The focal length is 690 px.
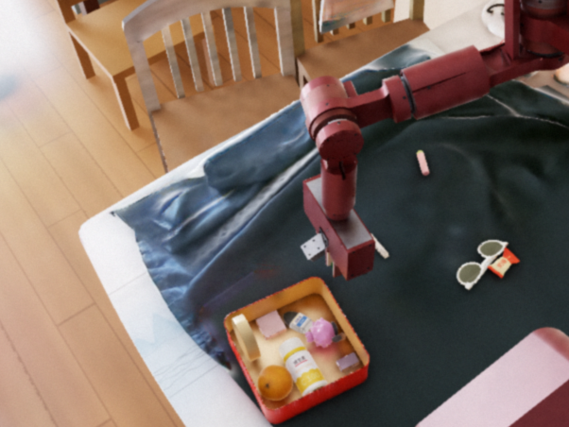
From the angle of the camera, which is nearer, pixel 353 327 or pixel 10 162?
pixel 353 327

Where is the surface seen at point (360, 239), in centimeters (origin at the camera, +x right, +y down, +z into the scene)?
(10.4, 3.5, 93.9)

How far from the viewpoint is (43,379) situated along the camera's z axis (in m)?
1.856

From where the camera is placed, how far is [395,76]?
85.9 centimetres

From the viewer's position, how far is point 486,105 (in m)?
1.371

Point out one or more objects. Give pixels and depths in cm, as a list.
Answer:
- chair (208,121): 178.4 cm
- white sunglasses (467,274): 115.9 cm
- pale pink square block (274,322): 111.7 cm
- jar lid (243,327): 104.5 cm

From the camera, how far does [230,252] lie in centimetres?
119.1

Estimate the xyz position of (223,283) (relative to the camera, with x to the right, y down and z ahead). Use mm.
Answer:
(-104, 120, 1173)

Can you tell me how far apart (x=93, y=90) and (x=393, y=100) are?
6.259 feet

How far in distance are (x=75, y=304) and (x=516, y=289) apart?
4.294 ft

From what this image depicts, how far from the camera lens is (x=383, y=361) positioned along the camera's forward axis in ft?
3.560

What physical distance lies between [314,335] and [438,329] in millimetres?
206

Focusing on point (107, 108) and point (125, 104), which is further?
point (107, 108)

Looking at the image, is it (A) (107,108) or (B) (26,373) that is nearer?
(B) (26,373)

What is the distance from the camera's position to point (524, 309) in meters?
1.128

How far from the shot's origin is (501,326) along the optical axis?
1.111 m

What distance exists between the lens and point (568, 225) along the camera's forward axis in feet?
4.010

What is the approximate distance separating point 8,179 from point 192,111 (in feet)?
2.782
